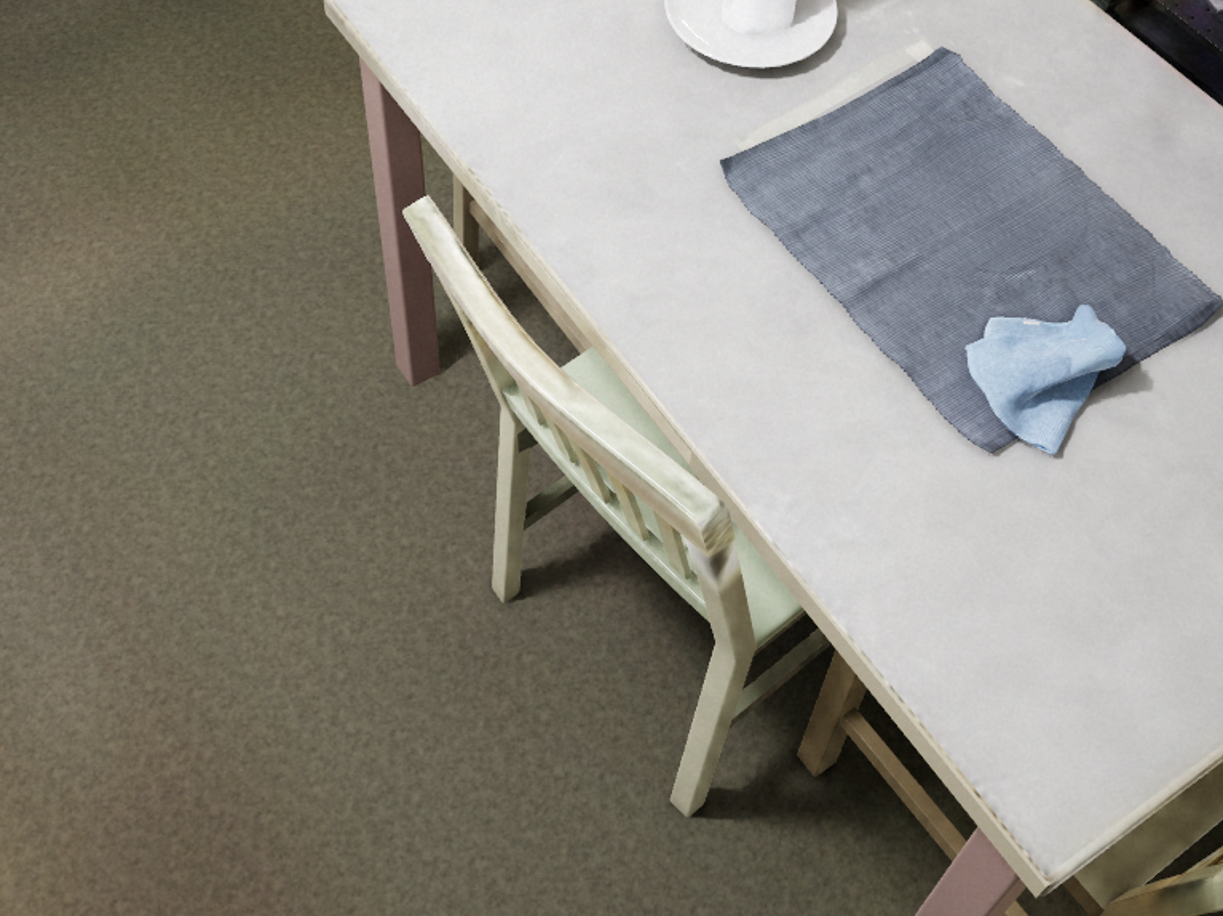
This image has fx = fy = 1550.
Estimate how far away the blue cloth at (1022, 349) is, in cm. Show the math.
Physical span ≈ 11.6 cm
Endpoints: (986, 323), (1088, 395)
Apparent span = √((1088 - 986)² + (395 - 323)²) = 125 px
Depth = focal length × physical span / apparent span = 1550 × 11.6 / 125 = 143.8 cm
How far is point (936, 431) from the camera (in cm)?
145.4
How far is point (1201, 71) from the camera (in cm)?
178.1
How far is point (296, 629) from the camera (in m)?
2.144
